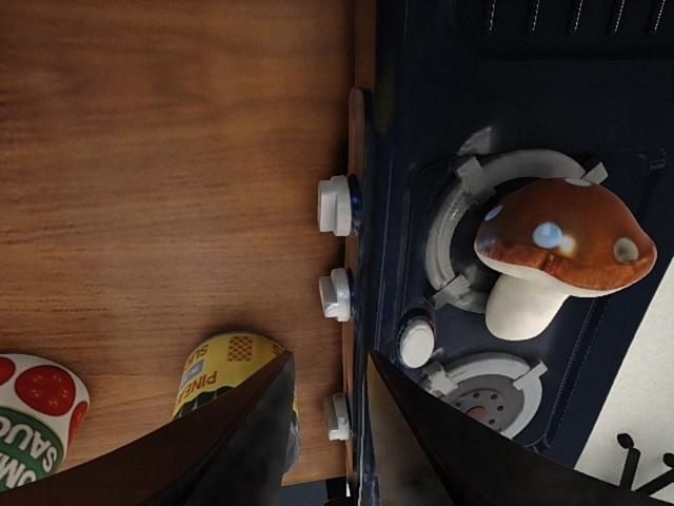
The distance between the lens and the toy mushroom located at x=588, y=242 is 11.8 cm.
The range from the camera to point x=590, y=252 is 11.8 cm.
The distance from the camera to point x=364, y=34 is 14.6 cm.
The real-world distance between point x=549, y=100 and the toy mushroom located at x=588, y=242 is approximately 5.9 cm.
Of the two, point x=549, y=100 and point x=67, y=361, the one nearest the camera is point x=549, y=100.
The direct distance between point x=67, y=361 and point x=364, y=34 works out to 22.8 cm.
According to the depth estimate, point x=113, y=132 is 16.7 cm from the camera.
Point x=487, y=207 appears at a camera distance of 16.0 cm.
